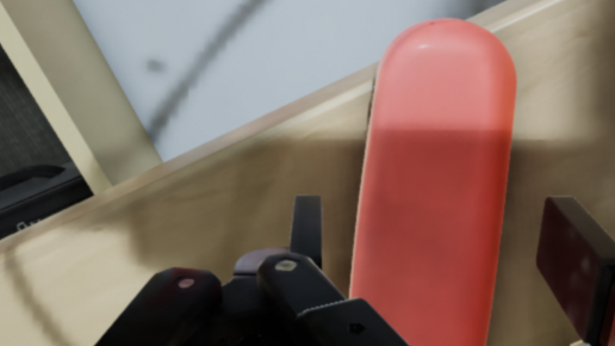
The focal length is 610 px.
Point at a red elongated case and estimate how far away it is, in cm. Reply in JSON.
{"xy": [434, 234], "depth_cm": 17.6}
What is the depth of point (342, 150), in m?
0.186
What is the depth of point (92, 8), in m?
0.372
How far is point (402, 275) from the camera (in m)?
0.181
